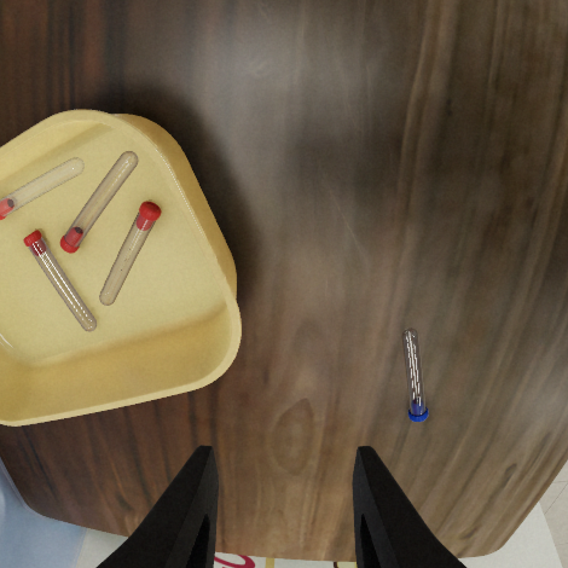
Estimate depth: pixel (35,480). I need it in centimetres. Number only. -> 42.2
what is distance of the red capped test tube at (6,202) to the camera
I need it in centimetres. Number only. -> 25.0
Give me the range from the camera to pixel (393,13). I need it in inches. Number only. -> 7.9
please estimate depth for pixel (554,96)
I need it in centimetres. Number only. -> 21.2
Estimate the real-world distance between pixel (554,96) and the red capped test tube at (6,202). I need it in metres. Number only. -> 0.345
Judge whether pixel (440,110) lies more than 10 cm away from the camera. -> Yes.
